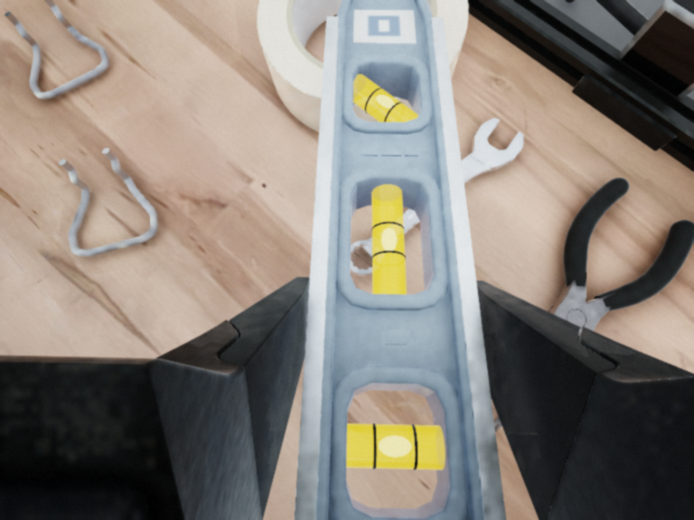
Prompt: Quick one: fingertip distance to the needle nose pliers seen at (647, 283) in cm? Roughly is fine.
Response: approx. 17 cm

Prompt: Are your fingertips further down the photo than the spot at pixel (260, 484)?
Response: no

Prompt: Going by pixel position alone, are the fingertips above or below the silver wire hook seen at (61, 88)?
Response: below

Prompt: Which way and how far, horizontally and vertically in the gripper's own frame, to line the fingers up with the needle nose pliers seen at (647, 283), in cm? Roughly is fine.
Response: right by 14 cm and down by 4 cm

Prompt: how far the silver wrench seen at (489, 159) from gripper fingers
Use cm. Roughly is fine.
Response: approx. 15 cm

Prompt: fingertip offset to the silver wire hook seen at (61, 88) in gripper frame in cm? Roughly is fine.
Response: left by 20 cm, up by 5 cm and forward by 18 cm

